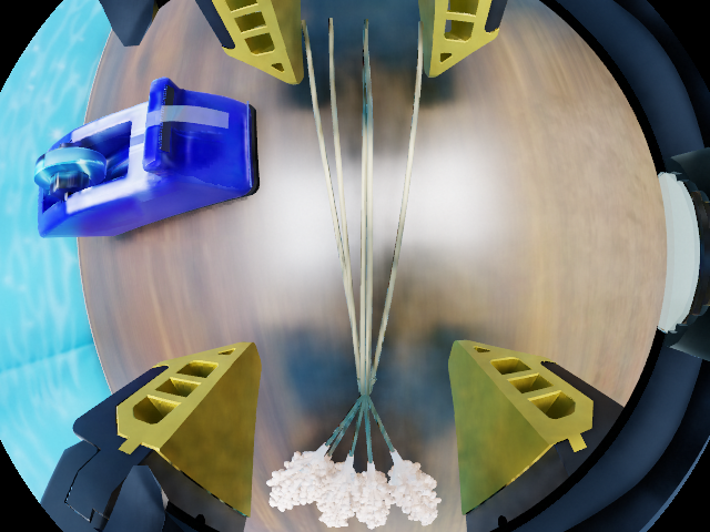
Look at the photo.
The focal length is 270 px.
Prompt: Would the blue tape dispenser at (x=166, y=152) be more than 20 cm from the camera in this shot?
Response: no

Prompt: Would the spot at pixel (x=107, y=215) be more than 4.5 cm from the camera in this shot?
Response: yes

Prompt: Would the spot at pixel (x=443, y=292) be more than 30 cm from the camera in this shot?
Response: no

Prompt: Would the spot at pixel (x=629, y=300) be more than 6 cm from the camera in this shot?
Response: yes

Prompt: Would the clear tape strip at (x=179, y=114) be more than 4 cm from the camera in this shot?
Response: yes

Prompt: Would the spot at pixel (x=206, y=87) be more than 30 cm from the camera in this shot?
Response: no

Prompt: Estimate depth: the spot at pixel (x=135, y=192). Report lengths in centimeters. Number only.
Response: 9.3

